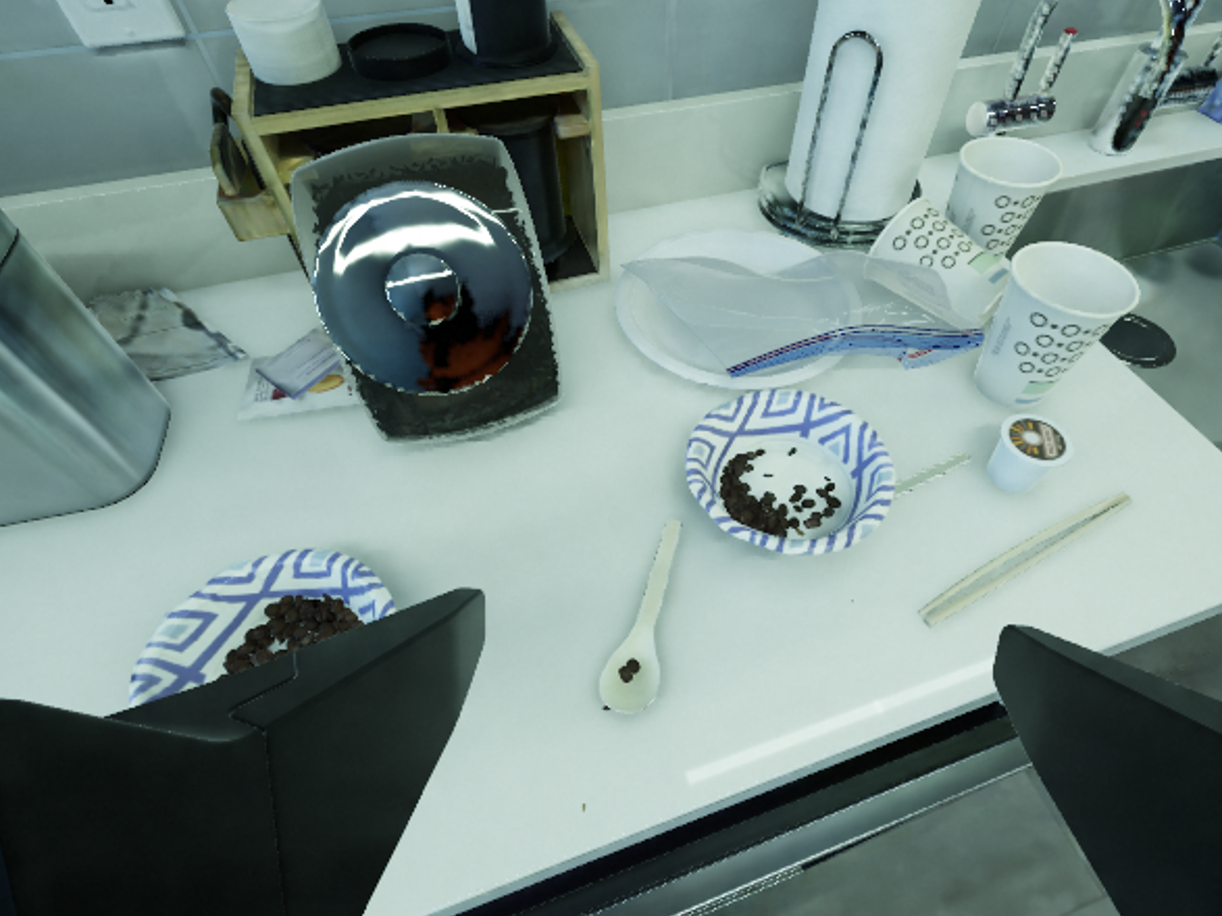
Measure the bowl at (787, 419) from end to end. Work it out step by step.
Real span ≈ 15.0 cm
Edges: (689, 437), (890, 504)
Span in the image = sqrt((890 - 689)^2 + (504 - 437)^2) = 212 px
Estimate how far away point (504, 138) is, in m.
0.527
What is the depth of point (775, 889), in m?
1.061
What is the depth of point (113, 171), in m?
0.561
